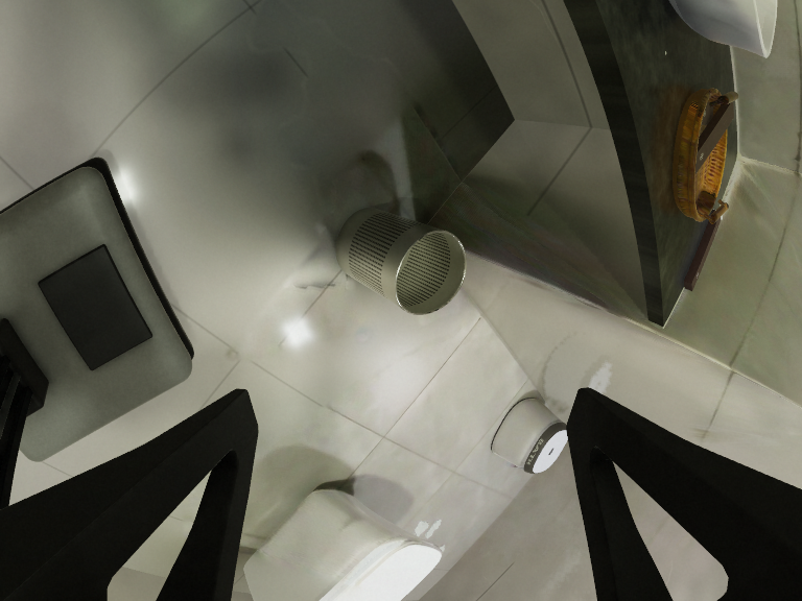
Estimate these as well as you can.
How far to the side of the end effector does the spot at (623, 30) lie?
For the spot at (623, 30): 22.1 centimetres right.
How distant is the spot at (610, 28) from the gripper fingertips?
My estimate: 40.0 centimetres.
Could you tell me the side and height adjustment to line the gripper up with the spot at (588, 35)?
It needs 17.9 centimetres right and 14.5 centimetres up.
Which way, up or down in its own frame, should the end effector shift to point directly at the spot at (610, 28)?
You'd move up.
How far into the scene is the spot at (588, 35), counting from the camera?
Roughly 31.4 centimetres from the viewpoint.
